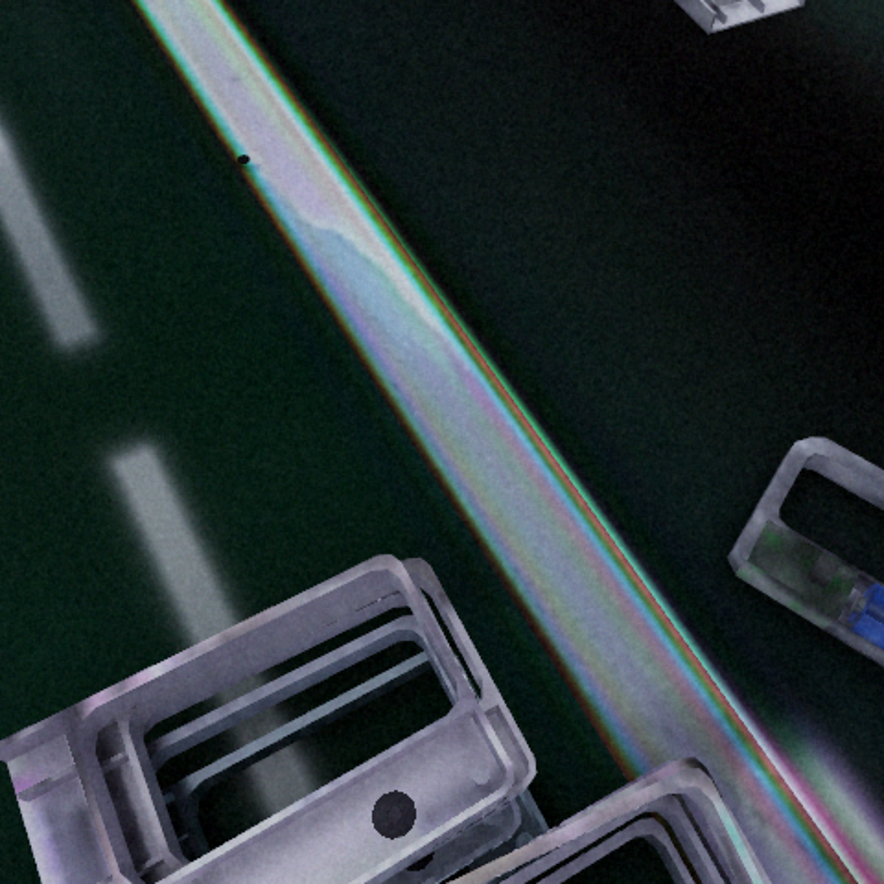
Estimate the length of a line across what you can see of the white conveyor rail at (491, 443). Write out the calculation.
Actual span: about 3.9 cm
Edge pixels: (437, 482), (526, 419)
Span in pixels = sqrt((526 - 437)^2 + (482 - 419)^2) = 109 px
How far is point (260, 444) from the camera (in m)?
0.279
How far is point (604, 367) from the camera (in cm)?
31.3
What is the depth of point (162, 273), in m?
0.311
